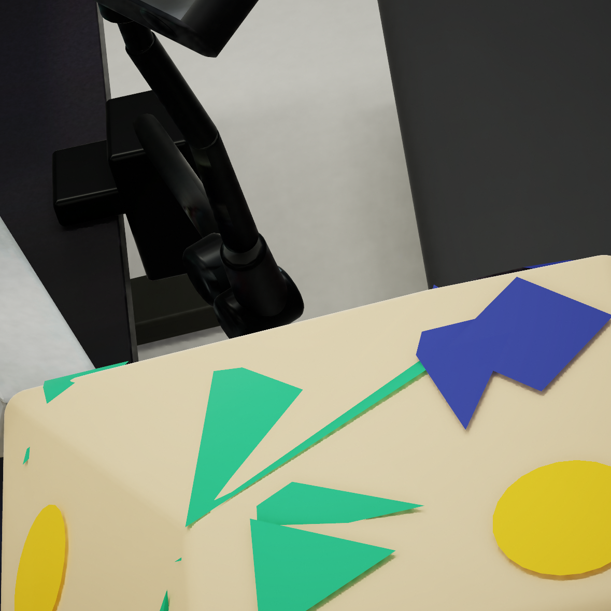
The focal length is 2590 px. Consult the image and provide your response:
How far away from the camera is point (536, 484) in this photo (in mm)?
583

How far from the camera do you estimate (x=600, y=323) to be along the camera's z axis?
617mm

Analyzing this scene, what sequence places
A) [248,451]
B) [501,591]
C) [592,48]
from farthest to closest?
[592,48], [248,451], [501,591]

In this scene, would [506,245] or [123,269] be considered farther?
[506,245]

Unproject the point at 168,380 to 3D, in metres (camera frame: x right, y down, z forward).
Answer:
(-0.036, 0.020, 0.681)

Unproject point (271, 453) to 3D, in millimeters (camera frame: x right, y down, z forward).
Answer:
(-8, 35, 609)

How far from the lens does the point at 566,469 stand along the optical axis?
1.919 ft

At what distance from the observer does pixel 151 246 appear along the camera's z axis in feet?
4.80

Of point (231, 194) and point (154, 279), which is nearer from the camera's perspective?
point (231, 194)

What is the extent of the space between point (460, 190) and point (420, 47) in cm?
20.2

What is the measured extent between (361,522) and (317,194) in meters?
1.96

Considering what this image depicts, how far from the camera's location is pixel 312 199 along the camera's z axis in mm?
2537

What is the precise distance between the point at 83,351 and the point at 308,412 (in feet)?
0.69

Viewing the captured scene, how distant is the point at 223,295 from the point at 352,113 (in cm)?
140.3

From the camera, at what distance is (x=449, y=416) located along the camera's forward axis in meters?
0.61

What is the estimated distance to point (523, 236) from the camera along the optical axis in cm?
207.8

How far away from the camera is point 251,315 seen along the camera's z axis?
1228 mm

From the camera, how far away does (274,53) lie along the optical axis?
2724 millimetres

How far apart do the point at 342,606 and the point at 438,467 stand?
1.75 inches

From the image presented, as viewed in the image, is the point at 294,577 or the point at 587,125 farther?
the point at 587,125

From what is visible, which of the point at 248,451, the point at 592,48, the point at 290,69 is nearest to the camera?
the point at 248,451

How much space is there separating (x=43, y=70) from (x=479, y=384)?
3.254 feet

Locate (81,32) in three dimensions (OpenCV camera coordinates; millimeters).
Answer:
(-138, -167, 1589)
